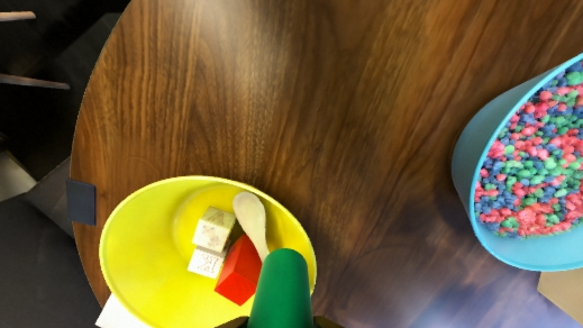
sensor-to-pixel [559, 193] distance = 7.4 inches
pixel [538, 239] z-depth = 7.7 inches
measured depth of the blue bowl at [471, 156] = 6.5 inches
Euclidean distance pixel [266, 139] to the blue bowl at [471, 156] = 6.5 inches
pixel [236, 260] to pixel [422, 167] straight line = 7.9 inches
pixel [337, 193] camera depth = 9.0 inches
